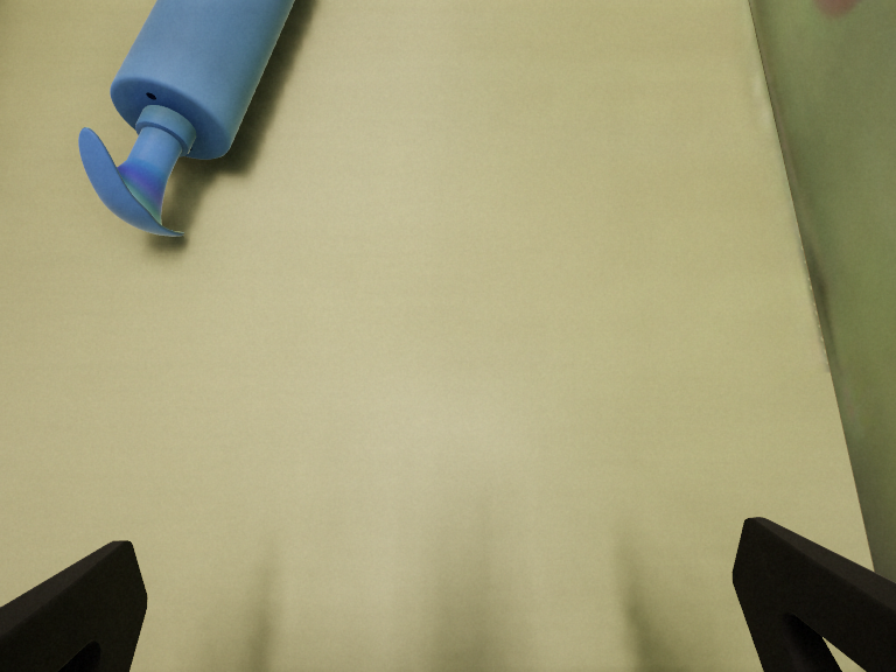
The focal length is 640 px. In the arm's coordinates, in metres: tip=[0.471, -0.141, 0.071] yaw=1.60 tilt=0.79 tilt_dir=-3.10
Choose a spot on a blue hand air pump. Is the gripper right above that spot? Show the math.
Blue hand air pump: pixel (200, 53)
Spot straight below the gripper: (443, 562)
Offset right in the image ≈ -0.073 m
Offset up in the image ≈ 0.159 m
Image right, in the arm's axes = (cos(yaw), sin(yaw)) = (cos(1.60), sin(1.60)) = (-0.029, 1.000)
Image up, in the arm's axes = (-sin(yaw), cos(yaw)) = (-1.000, -0.029)
Move = offset right × image right + offset up × image up = -0.073 × (-0.029, 1.000) + 0.159 × (-1.000, -0.029) = (-0.157, -0.078) m
New position = tip + move = (0.471, -0.141) + (-0.157, -0.078) = (0.314, -0.219) m
Distance to move = √((-0.157)² + (-0.078)²) = 0.175 m
Lined up (within 0.02 m)? 0.175 ≥ 0.02, so no
